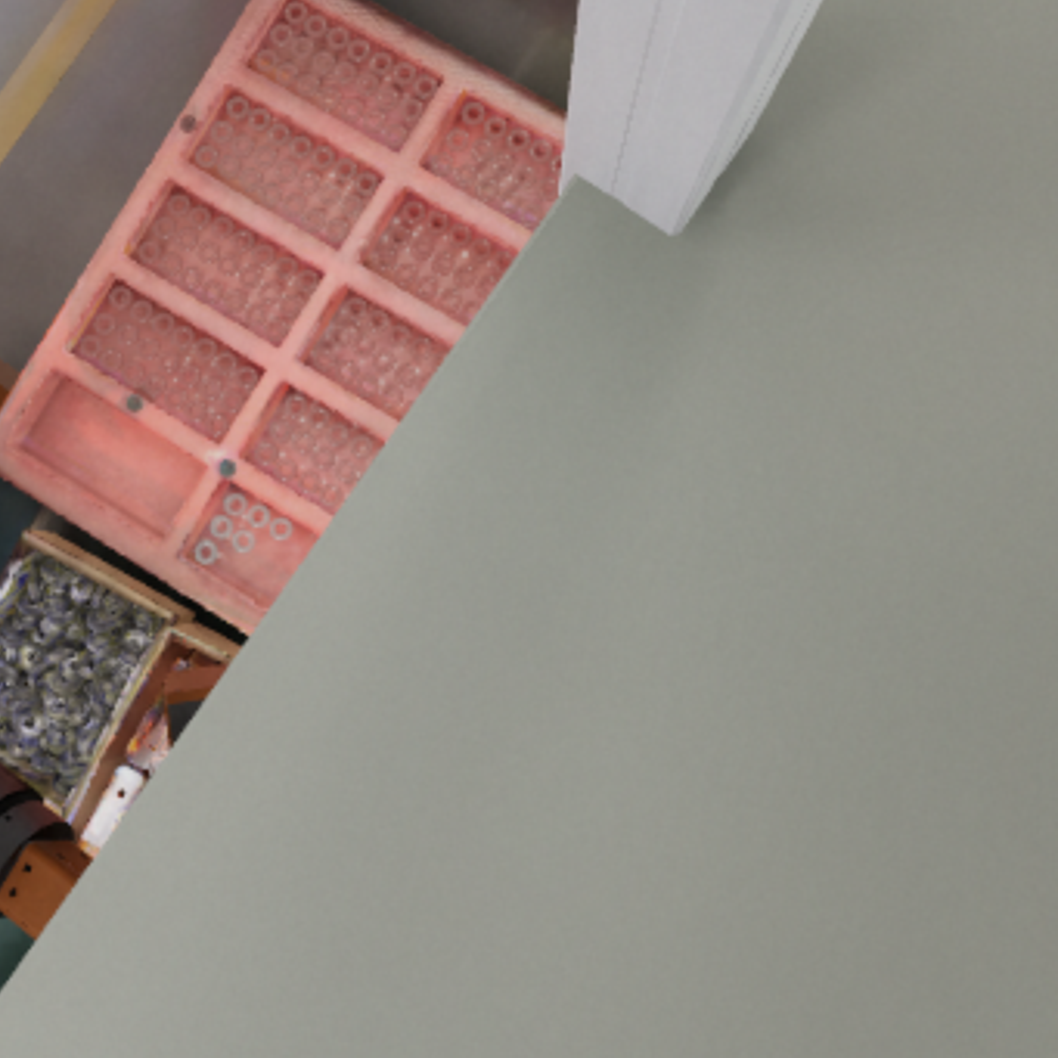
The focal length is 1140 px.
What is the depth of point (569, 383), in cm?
35.5
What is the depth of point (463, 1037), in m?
0.348
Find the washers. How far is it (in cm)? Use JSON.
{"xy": [187, 262], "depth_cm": 83.1}
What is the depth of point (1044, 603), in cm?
34.1
